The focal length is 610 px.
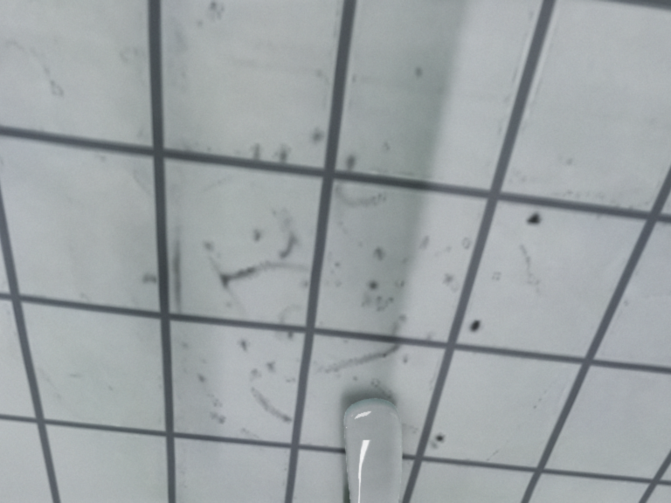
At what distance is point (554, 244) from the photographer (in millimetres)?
151

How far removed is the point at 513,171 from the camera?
0.462 ft

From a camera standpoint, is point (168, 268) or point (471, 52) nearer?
point (471, 52)

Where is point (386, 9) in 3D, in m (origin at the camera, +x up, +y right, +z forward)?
(0.049, 0.010, 0.123)

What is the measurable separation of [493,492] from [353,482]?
2.13 inches

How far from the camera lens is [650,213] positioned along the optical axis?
14.4cm

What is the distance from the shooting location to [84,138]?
0.141 meters

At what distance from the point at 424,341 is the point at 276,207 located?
0.057 metres

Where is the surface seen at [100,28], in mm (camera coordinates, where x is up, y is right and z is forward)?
(46, -48, 128)

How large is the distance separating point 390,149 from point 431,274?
0.036 meters

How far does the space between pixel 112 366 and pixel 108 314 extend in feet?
0.062

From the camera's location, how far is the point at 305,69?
130mm

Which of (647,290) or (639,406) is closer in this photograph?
(647,290)

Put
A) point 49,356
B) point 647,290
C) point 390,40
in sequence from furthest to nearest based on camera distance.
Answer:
point 49,356 → point 647,290 → point 390,40

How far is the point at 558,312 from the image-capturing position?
162mm

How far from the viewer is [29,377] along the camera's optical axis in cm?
18.2

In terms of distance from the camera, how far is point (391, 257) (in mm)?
155
